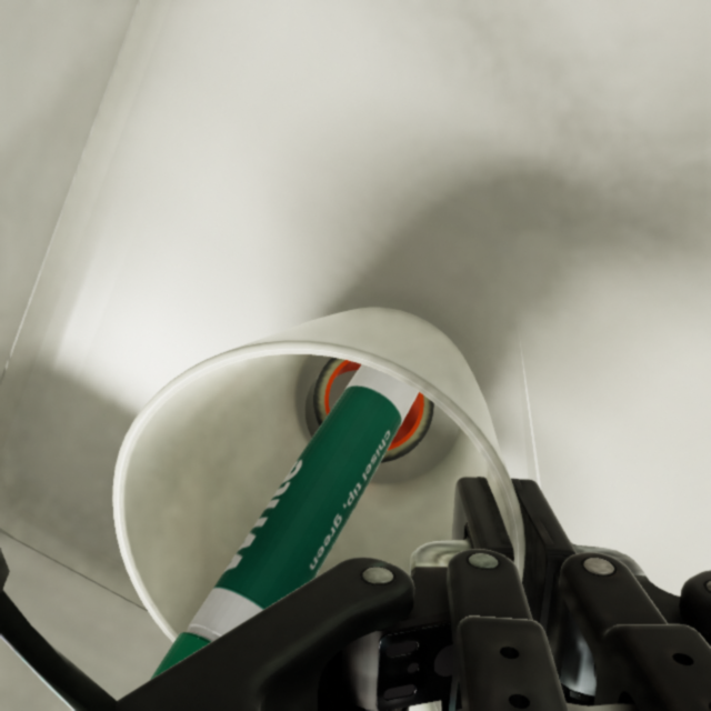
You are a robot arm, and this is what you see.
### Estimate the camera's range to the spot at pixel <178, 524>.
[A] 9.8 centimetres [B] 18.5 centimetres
B

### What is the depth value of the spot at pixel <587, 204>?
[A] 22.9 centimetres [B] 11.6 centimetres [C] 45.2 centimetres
A

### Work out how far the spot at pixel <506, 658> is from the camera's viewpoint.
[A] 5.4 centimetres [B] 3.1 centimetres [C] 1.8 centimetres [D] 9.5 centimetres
D

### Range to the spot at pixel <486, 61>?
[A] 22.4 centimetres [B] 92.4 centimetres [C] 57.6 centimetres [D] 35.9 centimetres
A

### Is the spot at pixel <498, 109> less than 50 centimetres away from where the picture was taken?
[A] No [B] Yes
B

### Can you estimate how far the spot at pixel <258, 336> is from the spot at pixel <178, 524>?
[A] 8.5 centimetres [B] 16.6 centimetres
A

